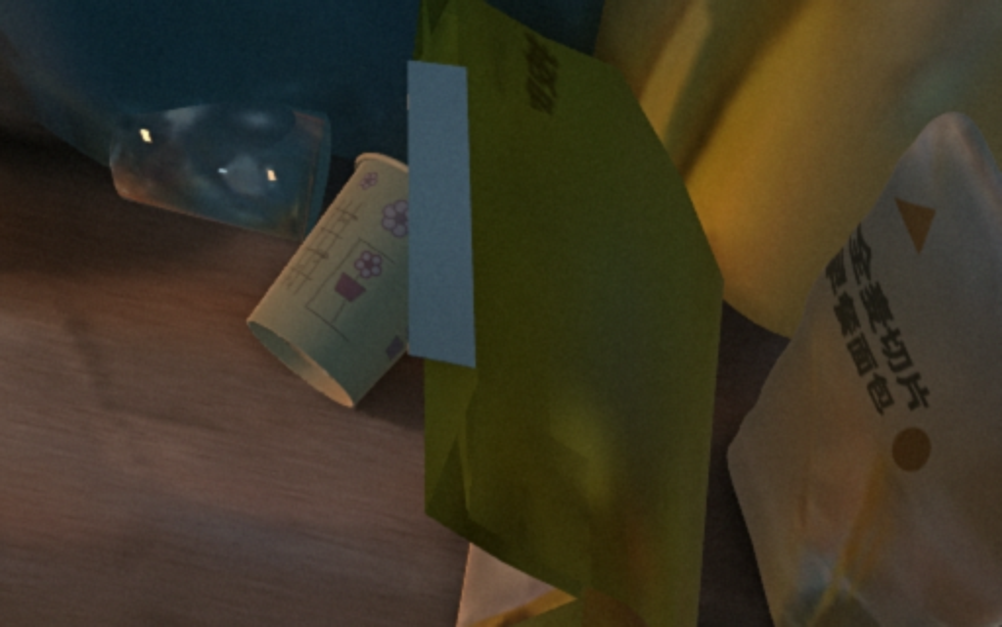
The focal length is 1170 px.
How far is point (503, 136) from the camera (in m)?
0.27
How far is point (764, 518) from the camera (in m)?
0.45
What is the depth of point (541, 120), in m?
0.28
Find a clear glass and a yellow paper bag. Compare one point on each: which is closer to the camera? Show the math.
Clear glass: at (247, 144), depth ≈ 47.8 cm
Yellow paper bag: at (550, 273), depth ≈ 26.6 cm
Compare the depths: 26.6 < 47.8
Closer: yellow paper bag
